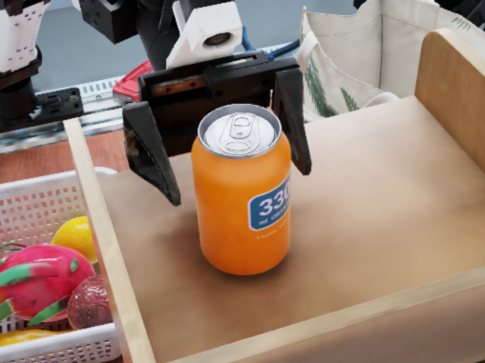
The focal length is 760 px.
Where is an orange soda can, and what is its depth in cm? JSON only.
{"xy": [260, 169], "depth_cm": 47.6}
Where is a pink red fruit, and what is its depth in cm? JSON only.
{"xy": [26, 278], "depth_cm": 85.7}
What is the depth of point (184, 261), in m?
0.564
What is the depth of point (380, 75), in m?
1.079
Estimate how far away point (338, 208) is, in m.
0.591
